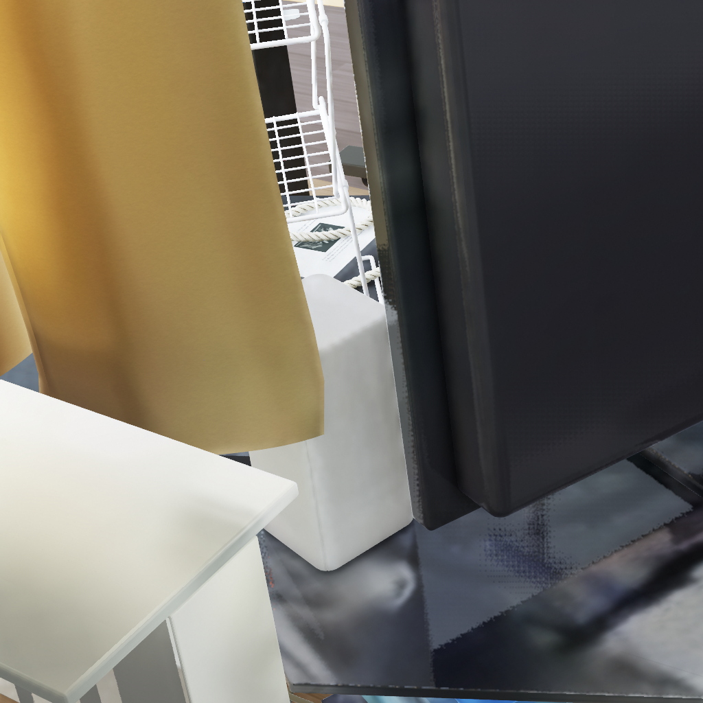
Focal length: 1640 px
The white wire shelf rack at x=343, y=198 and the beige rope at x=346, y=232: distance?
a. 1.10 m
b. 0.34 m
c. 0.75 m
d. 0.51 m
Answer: b
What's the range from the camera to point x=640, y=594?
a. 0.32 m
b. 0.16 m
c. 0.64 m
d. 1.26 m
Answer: d
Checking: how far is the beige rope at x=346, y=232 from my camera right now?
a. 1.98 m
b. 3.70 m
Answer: a
